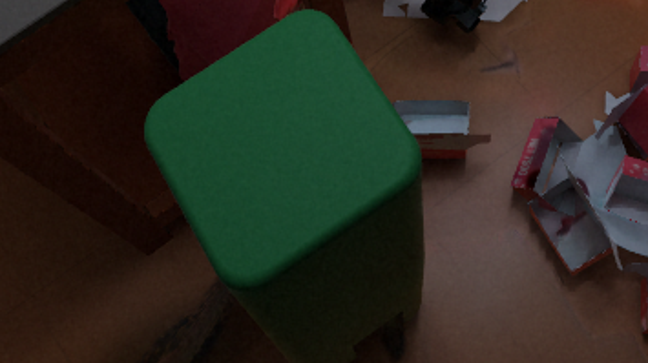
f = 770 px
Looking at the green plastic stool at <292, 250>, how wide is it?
0.294 m
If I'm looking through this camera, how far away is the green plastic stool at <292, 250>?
0.933 m
